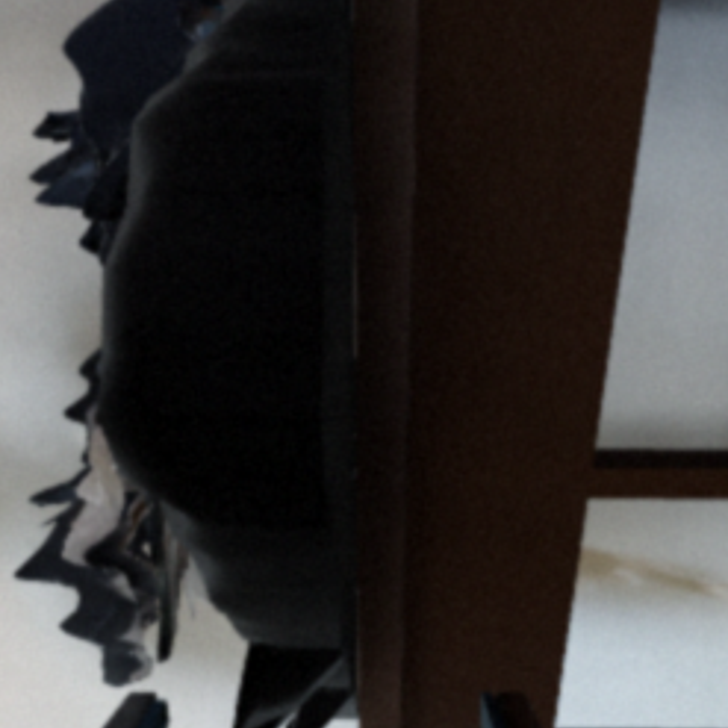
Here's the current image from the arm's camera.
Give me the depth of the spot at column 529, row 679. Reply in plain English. 254 mm, roughly.
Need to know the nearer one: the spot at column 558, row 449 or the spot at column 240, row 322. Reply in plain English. The spot at column 240, row 322 is the nearer one.
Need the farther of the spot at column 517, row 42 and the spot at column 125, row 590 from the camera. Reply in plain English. The spot at column 125, row 590 is farther.
